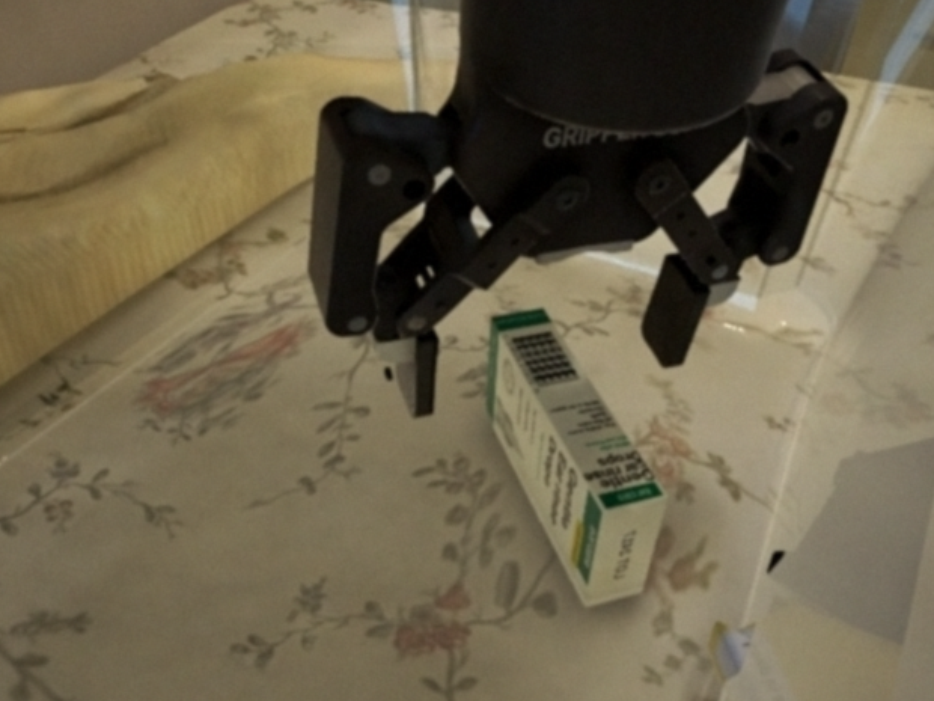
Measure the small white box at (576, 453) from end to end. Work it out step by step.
Physical size ≈ 11.1 cm
Opposite edges: (504, 314), (644, 583)
Apparent size = √((644 - 504)² + (583 - 314)²) = 303 px
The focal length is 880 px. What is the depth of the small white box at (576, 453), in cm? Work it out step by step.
Distance = focal length · physical size / apparent size = 880 · 11.1 / 303 = 32.2 cm
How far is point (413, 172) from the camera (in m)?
0.210
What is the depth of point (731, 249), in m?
0.278
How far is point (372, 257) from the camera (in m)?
0.226
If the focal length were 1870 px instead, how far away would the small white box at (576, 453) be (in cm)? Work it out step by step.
Distance = focal length · physical size / apparent size = 1870 · 11.1 / 303 = 68.5 cm
